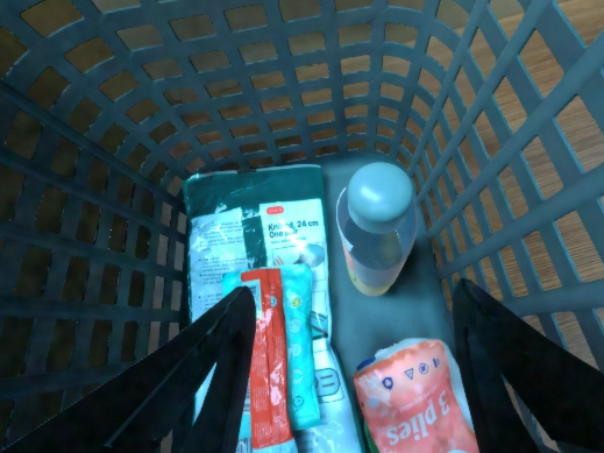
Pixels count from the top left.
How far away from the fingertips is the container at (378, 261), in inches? Approximately 2.1 in.
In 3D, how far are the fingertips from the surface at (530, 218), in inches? Approximately 3.7 in.
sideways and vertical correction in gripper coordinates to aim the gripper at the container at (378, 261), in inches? Right 0.7 in, down 0.9 in.
